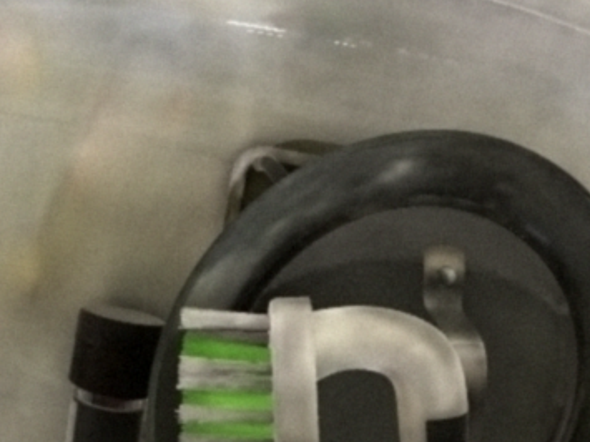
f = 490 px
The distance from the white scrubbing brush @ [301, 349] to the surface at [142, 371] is 0.13 m.
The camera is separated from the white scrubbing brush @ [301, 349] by 0.10 m.
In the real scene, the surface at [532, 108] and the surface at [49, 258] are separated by 0.27 m, point to point.
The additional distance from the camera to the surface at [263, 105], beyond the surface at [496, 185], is 0.05 m.
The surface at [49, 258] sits 0.23 m from the camera.
